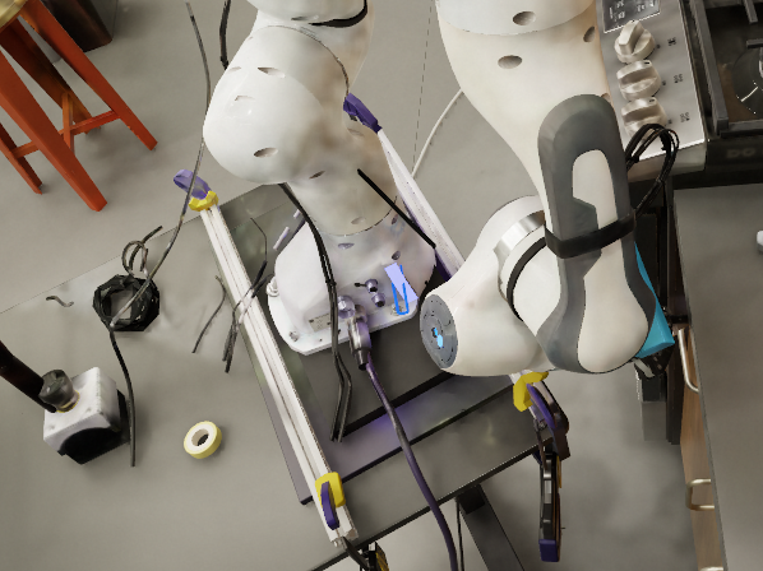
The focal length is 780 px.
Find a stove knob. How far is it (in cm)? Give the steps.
Position in the image: (641, 73)
Endpoints: (618, 85), (658, 75)
Size in pixels = sqrt((658 - 618)^2 + (85 - 75)^2) = 41 px
Physical size: about 4.9 cm
Depth = focal length * physical size / size in pixels = 780 * 4.9 / 41 = 93.2 cm
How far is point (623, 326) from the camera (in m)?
0.61
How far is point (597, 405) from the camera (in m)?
1.73
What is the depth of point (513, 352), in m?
0.71
